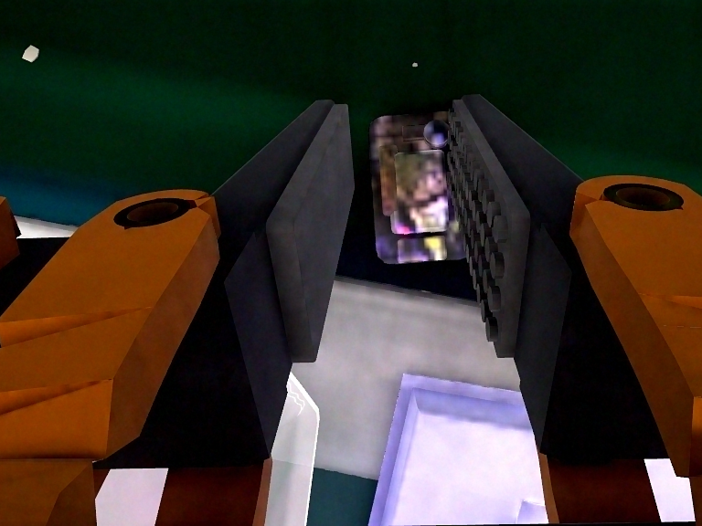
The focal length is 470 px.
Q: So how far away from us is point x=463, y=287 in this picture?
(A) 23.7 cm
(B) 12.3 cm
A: (B)
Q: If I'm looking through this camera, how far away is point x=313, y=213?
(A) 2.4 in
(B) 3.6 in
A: (A)
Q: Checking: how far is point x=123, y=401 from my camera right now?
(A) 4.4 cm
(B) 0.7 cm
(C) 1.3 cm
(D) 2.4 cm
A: (D)
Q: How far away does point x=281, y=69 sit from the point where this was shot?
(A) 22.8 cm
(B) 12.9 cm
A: (B)
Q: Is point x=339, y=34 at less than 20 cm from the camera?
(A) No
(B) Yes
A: (B)
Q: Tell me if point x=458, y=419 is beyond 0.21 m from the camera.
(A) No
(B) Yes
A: (A)
